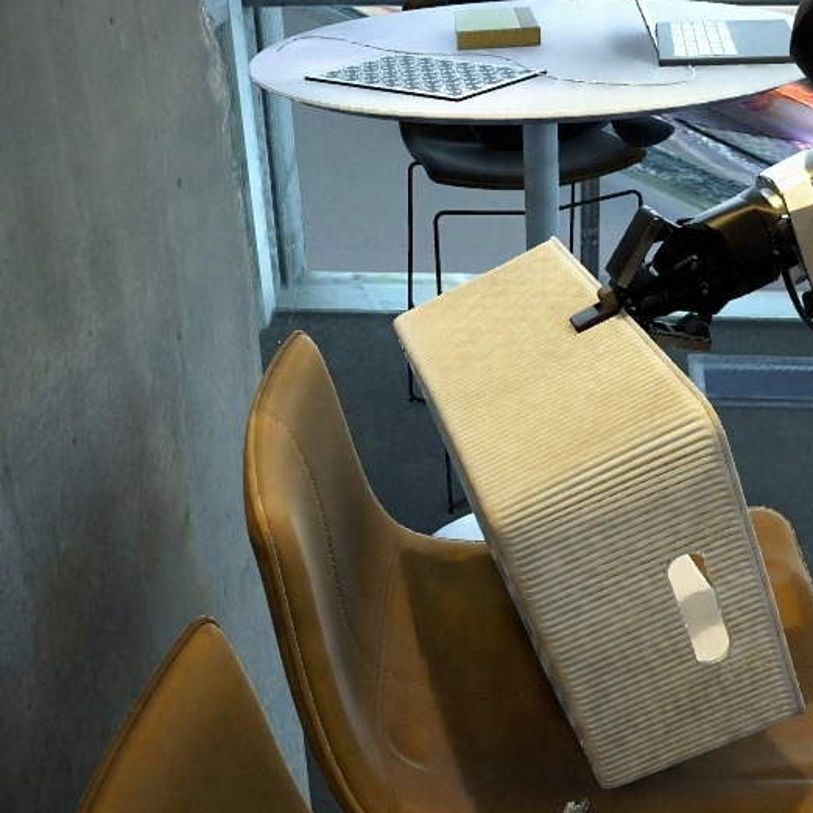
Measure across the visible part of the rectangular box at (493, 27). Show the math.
Physical size ≈ 13.6 cm
Endpoints: (455, 30), (538, 25)
Apparent size = sqrt((538 - 455)^2 + (30 - 25)^2) = 83 px
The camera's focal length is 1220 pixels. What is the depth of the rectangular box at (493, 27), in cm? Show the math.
Depth = focal length * physical size / apparent size = 1220 * 13.6 / 83 = 199.9 cm
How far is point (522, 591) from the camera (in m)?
0.803
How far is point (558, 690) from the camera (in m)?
1.009
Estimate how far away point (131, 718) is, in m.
0.643
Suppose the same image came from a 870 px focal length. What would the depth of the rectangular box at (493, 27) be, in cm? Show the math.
Depth = focal length * physical size / apparent size = 870 * 13.6 / 83 = 142.6 cm
